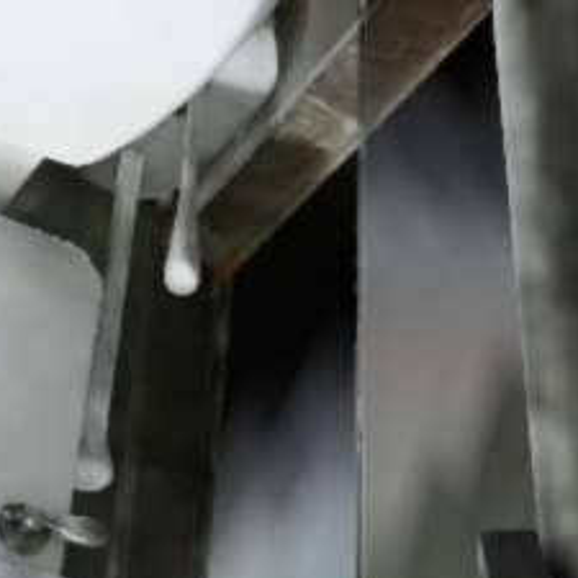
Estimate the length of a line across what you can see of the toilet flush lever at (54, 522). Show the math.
Physical span ~ 8.2 cm
Edge pixels: (2, 507), (107, 538)
Span in pixels = sqrt((107 - 2)**2 + (538 - 507)**2) = 109 px
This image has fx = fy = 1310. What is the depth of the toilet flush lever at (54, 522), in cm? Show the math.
Distance from the camera = focal length * physical span / span in pixels = 1310 * 8.2 / 109 = 98.6 cm
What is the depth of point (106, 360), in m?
1.263
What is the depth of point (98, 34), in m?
0.977
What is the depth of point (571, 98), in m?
0.209
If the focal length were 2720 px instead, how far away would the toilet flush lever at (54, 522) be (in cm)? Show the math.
Distance from the camera = focal length * physical span / span in pixels = 2720 * 8.2 / 109 = 204.6 cm
